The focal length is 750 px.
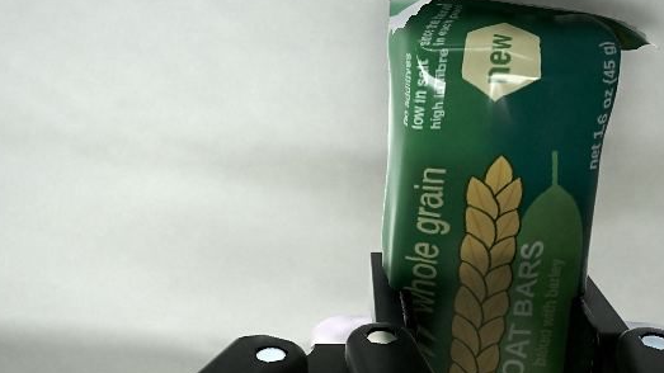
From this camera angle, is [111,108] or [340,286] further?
[340,286]

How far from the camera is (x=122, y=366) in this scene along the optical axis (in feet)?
1.185

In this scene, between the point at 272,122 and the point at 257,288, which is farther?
the point at 257,288

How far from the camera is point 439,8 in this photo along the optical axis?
138mm

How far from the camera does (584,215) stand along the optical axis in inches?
5.56

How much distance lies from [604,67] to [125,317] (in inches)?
9.21

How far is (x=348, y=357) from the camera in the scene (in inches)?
4.88

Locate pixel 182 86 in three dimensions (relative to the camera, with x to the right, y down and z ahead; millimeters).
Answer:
(-36, -24, 181)

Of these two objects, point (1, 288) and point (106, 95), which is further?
point (1, 288)

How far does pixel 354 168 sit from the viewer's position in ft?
0.687

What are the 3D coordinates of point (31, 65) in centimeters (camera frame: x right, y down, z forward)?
(-7.0, -2.8, 17.6)

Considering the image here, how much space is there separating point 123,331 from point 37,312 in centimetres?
3.6

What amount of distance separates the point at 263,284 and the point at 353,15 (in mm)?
142

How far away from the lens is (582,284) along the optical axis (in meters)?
0.147

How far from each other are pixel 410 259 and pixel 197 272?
0.140 metres

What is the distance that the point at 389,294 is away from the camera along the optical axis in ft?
0.484

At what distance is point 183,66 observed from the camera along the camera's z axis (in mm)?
175
